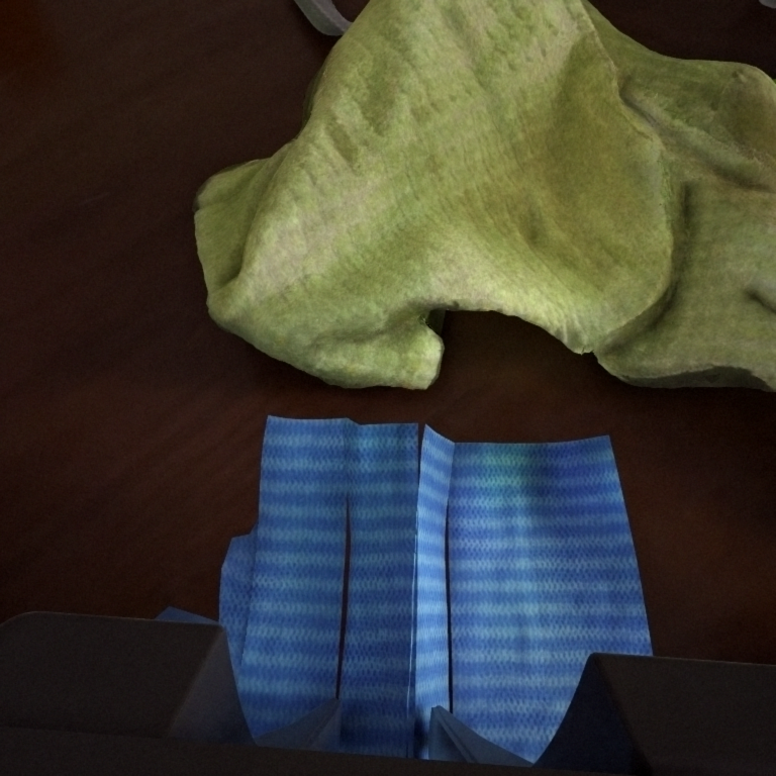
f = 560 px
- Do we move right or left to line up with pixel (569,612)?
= right
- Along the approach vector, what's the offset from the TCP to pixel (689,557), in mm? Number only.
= 97
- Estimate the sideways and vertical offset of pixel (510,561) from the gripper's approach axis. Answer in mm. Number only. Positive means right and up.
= (39, 18)
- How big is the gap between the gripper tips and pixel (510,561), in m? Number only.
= 0.059
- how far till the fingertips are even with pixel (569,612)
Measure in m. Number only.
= 0.032
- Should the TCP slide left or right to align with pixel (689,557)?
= right
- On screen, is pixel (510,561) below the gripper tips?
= no
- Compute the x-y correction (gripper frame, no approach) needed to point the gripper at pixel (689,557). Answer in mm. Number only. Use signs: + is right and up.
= (126, -20)
